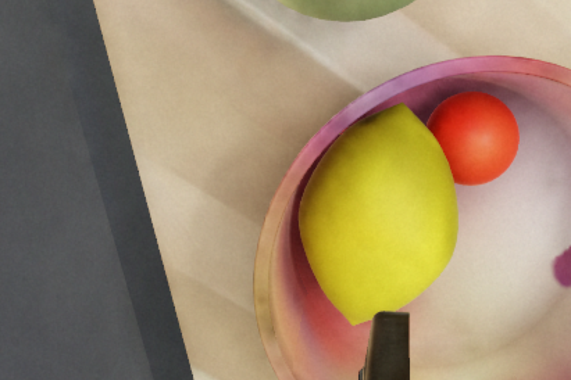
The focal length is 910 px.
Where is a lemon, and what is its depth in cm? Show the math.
Location: (368, 230)
Endpoints: (305, 251), (452, 177)
Size in pixels = √((452 − 305)² + (251 − 177)²) = 165 px
True size ≈ 4.6 cm
Depth = focal length × true size / size in pixels = 910 × 4.6 / 165 = 25.4 cm
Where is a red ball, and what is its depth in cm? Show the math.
Location: (489, 140)
Endpoints: (456, 94), (498, 177)
Size in pixels = √((498 − 456)² + (177 − 94)²) = 93 px
True size ≈ 2.7 cm
Depth = focal length × true size / size in pixels = 910 × 2.7 / 93 = 26.4 cm
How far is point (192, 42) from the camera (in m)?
0.26
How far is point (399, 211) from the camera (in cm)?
24.5
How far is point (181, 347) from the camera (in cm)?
29.3
